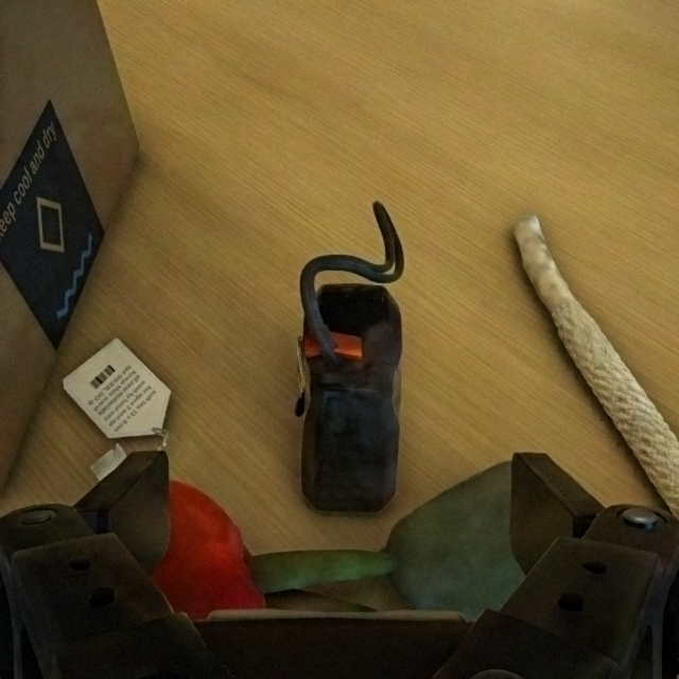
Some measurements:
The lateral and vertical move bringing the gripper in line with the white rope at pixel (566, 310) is 10 centimetres to the right and 3 centimetres up.
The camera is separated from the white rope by 30 centimetres.
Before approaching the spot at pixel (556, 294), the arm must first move 10 centimetres to the right and 3 centimetres up.
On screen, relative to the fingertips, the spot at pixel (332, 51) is higher.
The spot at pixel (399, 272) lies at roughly 26 centimetres from the camera.
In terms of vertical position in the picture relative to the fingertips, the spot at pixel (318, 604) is further down.
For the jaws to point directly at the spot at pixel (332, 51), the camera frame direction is up.
